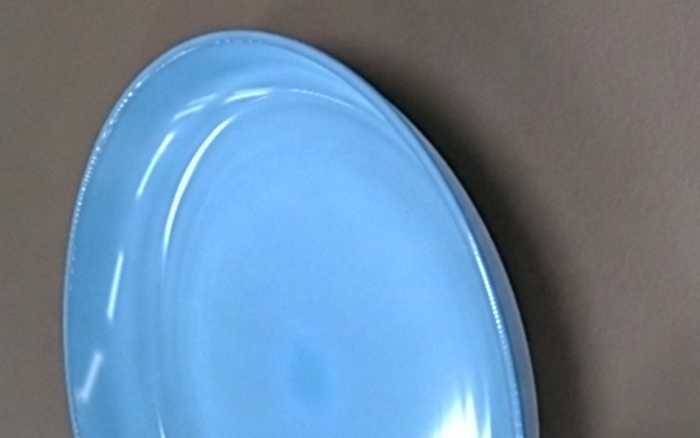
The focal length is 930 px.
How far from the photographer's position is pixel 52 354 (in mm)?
416

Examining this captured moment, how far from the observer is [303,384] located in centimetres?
28.1

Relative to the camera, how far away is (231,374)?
0.308m

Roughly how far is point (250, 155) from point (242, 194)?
0.013 metres

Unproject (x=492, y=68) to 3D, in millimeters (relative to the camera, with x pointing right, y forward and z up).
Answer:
(34, 222, 37)

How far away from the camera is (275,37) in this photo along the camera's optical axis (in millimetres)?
236

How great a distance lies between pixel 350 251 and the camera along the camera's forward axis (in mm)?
259

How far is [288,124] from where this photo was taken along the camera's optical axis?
0.902 ft

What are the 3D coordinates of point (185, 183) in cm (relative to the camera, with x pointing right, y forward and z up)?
(-5.2, 31.5, 1.2)

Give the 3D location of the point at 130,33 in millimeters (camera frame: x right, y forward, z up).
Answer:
(-76, 346, 66)

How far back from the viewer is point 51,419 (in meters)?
0.423

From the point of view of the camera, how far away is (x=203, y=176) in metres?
0.310

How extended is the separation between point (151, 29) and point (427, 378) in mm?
167

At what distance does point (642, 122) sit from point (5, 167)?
317mm

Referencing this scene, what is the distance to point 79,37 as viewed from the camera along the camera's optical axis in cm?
37.3
